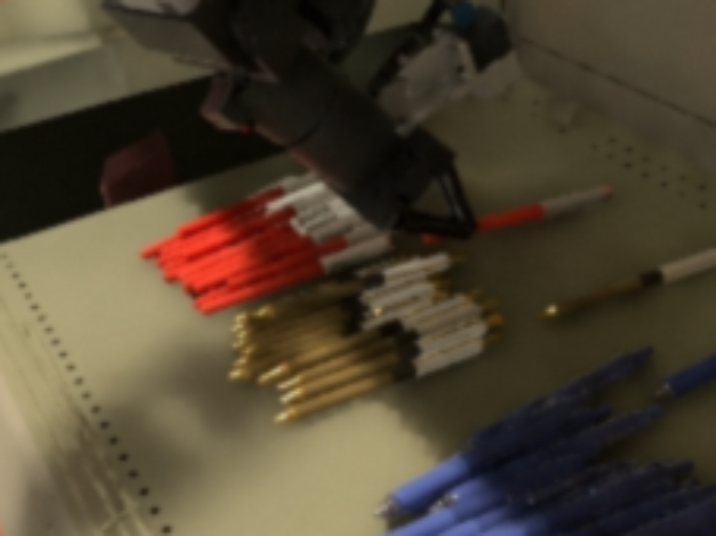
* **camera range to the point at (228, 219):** 84.2 cm
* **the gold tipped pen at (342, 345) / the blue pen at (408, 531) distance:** 15.8 cm
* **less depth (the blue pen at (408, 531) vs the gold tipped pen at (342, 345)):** The blue pen
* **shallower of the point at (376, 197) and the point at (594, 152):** The point at (376, 197)
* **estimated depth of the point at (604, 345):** 67.9 cm
